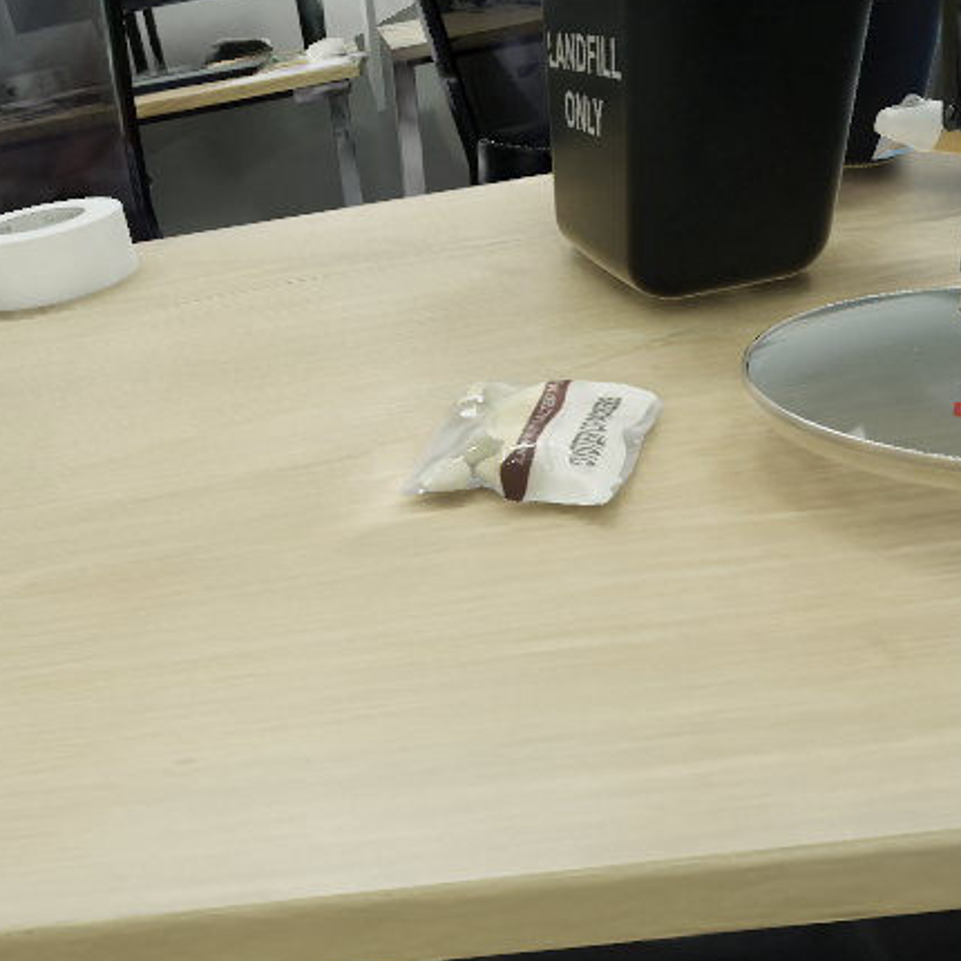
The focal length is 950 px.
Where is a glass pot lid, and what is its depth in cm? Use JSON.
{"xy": [886, 394], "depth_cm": 30.4}
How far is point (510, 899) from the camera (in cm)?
22.0
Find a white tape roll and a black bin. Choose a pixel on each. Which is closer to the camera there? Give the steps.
White tape roll: pixel (36, 262), depth ≈ 69.0 cm
Black bin: pixel (662, 23), depth ≈ 42.2 cm
Depths: 42.2 < 69.0
Answer: black bin
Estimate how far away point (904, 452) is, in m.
0.285
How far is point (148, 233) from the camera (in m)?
1.846
